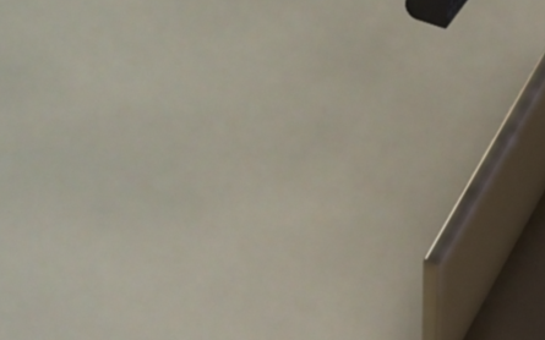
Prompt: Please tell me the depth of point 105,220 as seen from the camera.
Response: Around 48.8 cm.

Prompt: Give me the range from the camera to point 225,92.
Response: Around 50.8 cm.

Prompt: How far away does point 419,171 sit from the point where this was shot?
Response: Around 49.3 cm.

